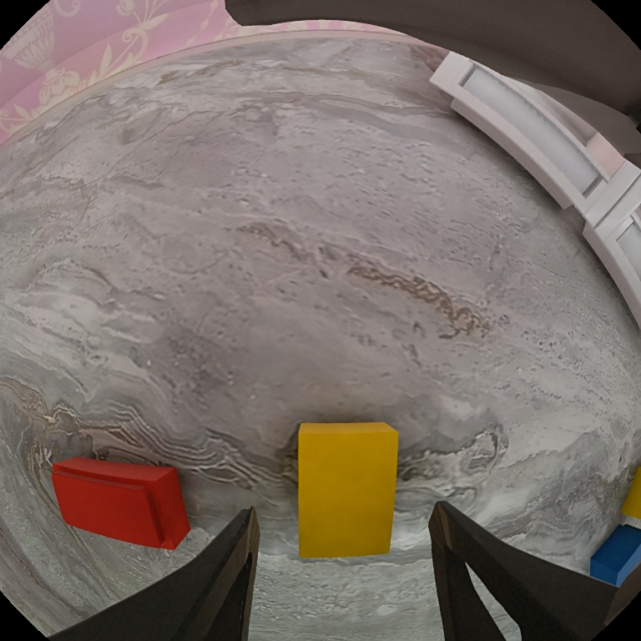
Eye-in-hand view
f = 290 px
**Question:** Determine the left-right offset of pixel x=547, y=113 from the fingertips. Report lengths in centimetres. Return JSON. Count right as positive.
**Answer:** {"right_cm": 10.7}

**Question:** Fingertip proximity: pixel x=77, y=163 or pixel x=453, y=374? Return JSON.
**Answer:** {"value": "pixel x=453, y=374"}

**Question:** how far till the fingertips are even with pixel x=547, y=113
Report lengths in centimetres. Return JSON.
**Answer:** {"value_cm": 4.4}

